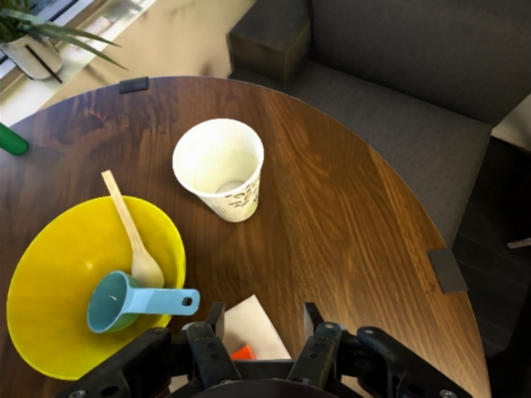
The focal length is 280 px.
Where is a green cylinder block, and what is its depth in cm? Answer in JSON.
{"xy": [11, 145], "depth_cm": 40.7}
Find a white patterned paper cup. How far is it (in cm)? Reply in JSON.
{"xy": [198, 165], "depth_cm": 31.8}
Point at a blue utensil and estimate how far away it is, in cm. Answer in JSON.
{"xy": [112, 313], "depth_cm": 31.4}
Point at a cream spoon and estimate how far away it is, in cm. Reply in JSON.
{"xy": [146, 273], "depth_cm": 31.2}
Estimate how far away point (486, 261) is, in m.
1.322
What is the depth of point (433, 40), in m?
1.041
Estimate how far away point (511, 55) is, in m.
0.961
